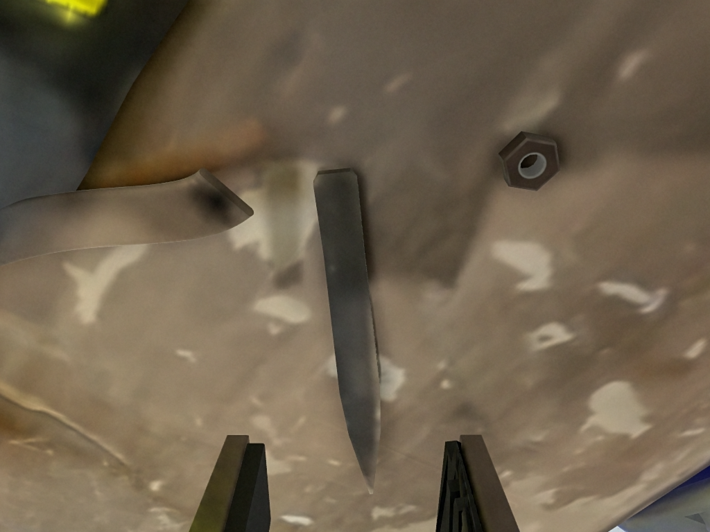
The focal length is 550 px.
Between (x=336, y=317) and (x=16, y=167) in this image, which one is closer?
(x=16, y=167)

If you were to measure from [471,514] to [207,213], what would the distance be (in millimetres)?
70

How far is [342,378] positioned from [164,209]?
0.069 metres

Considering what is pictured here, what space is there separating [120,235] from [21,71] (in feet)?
0.112

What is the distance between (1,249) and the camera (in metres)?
0.116

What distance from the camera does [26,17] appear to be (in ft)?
0.302

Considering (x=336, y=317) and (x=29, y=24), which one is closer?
(x=29, y=24)

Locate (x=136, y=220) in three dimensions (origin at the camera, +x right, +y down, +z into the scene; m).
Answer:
(-0.044, -0.009, 0.110)

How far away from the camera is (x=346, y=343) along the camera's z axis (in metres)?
0.144

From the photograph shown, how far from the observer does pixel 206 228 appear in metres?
0.107

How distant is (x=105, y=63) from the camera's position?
3.99 inches

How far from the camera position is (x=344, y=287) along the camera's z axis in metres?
0.136

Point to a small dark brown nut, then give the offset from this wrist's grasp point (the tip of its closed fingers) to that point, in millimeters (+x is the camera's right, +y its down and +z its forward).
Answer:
[534,143], offset (38, -65, 14)

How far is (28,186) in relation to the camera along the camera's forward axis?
110mm

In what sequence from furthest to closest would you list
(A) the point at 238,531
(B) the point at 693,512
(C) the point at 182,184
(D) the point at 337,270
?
(B) the point at 693,512, (D) the point at 337,270, (C) the point at 182,184, (A) the point at 238,531

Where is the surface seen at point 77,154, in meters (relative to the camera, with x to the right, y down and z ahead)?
(-0.056, -0.022, 0.109)

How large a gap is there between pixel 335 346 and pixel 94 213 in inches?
2.63

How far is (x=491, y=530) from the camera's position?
78mm
